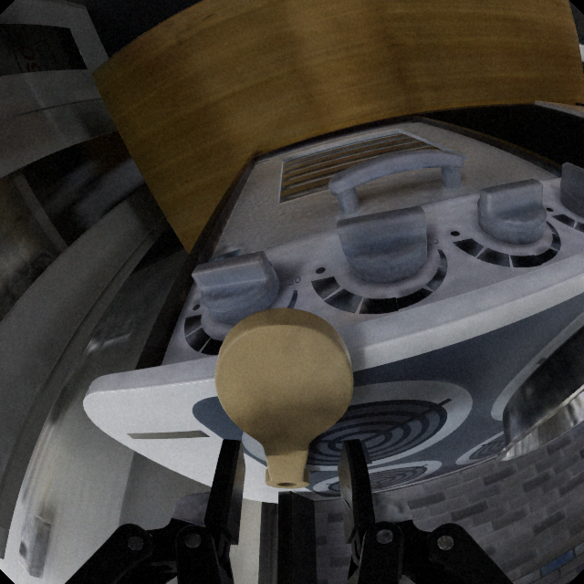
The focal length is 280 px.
Between pixel (113, 208) and pixel (237, 318), the more distant from the lens is pixel (113, 208).
In this image, the depth of the wooden spoon seen at (301, 370) is roughly 2.6 inches.
In the real scene, pixel (113, 208) and the stove knob seen at (516, 222) are separated by 28.1 inches, point to point.
Of pixel (214, 526) and the stove knob seen at (516, 222), the camera is closer to pixel (214, 526).
The image puts pixel (108, 243) at a depth of 20.2 inches.
